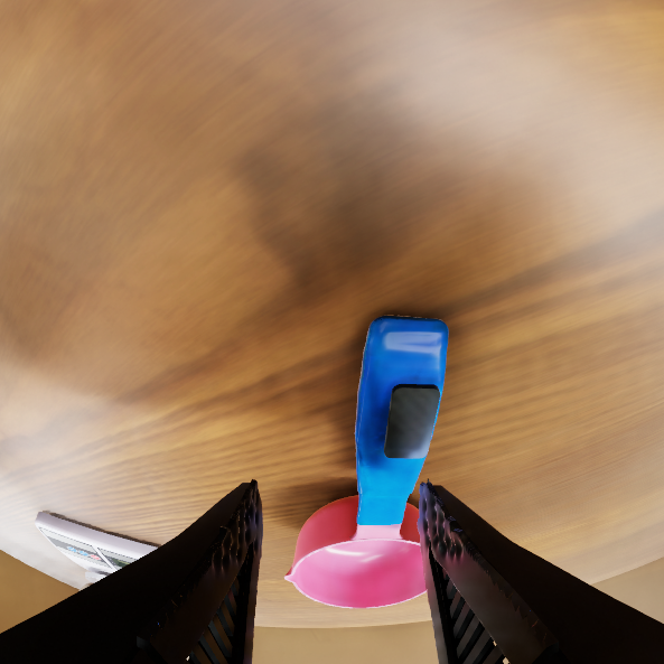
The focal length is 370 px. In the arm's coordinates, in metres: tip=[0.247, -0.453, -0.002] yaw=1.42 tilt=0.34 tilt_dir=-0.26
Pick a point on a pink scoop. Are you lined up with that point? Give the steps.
Pink scoop: pixel (357, 560)
Spot straight below the gripper: (345, 398)
Gap right in the image ≈ 0.011 m
Gap up in the image ≈ -0.122 m
Image right, in the arm's axes = (cos(yaw), sin(yaw)) = (cos(1.42), sin(1.42)) = (0.150, 0.989)
Image up, in the arm's axes = (-sin(yaw), cos(yaw)) = (-0.989, 0.150)
Move = gap right × image right + gap up × image up = 0.011 × (0.150, 0.989) + (-0.122) × (-0.989, 0.150) = (0.122, -0.007) m
Goal = tip + move = (0.247, -0.453) + (0.122, -0.007) = (0.369, -0.460) m
Distance to move = √(0.122² + (-0.007)²) = 0.122 m
Lined up (within 0.02 m)? 0.122 ≥ 0.02, so no
